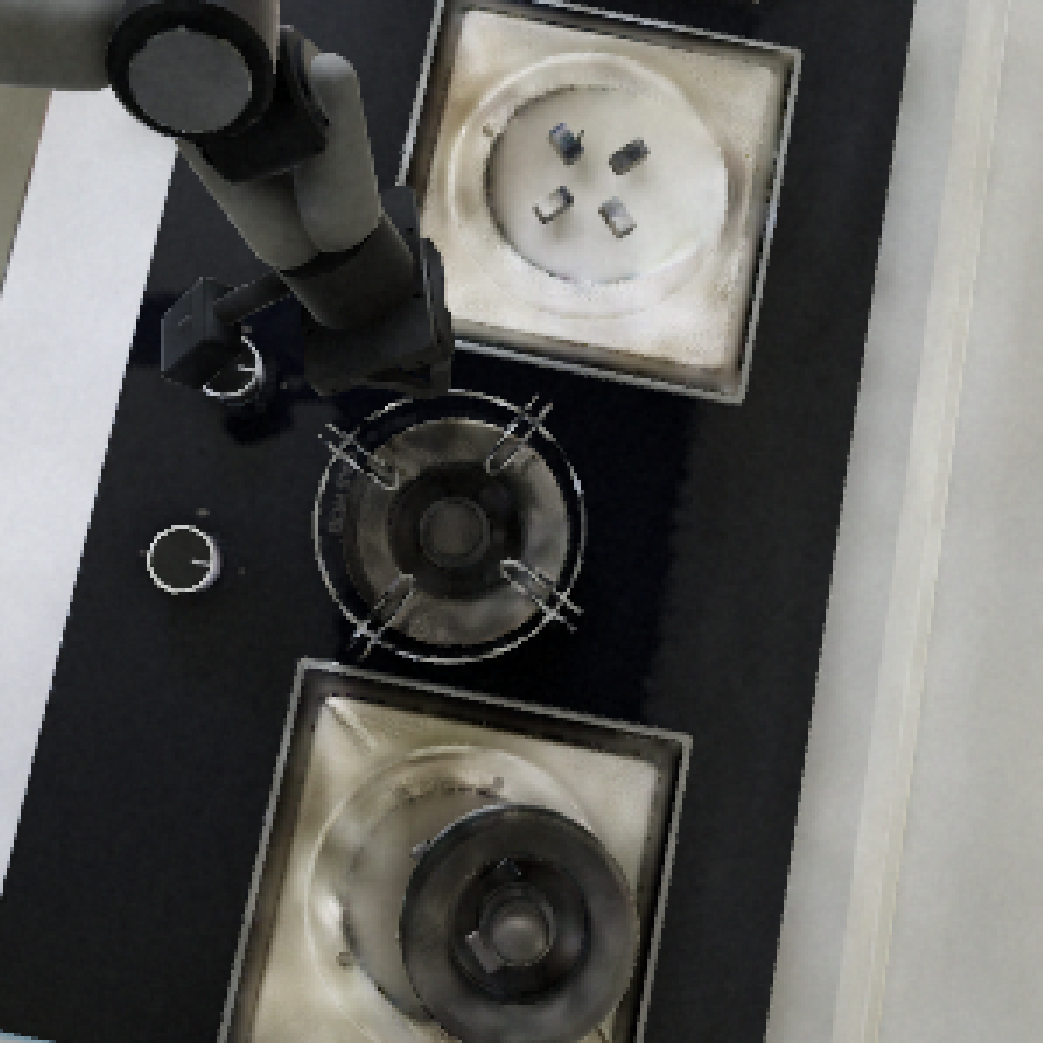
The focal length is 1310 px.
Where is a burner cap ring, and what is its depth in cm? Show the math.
Location: (456, 498)
Endpoints: (343, 533), (567, 533)
Size in the image = 567 − 343 = 224 px
True size ≈ 12.4 cm
Depth = focal length × true size ÷ size in the image = 1310 × 12.4 ÷ 224 = 72.5 cm
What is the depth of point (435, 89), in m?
0.795
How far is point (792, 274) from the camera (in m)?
0.787
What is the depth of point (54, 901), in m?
0.722
